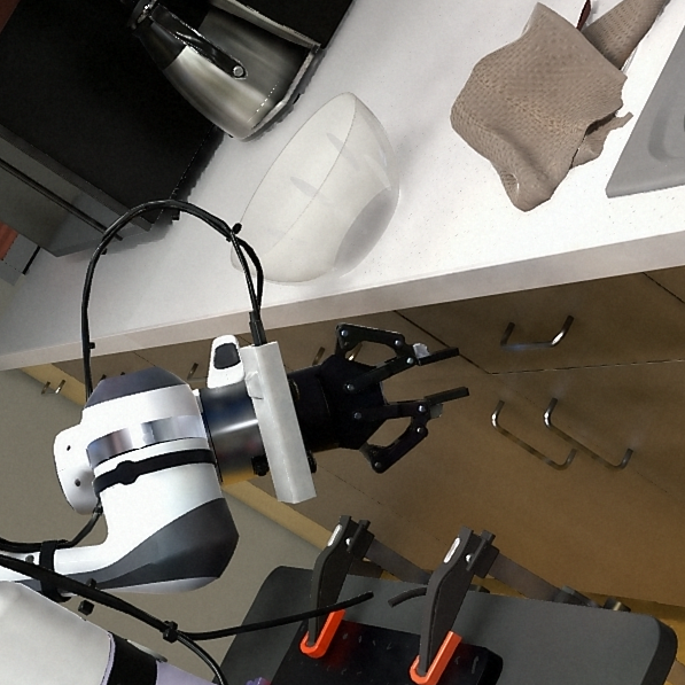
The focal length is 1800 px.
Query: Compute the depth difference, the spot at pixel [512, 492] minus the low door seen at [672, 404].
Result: ~0.61 m
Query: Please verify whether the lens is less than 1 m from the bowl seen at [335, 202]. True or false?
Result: false
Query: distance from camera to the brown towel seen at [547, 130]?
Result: ~1.41 m
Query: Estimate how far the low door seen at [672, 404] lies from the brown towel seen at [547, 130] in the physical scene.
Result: ~0.33 m
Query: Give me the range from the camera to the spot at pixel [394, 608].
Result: ~1.32 m
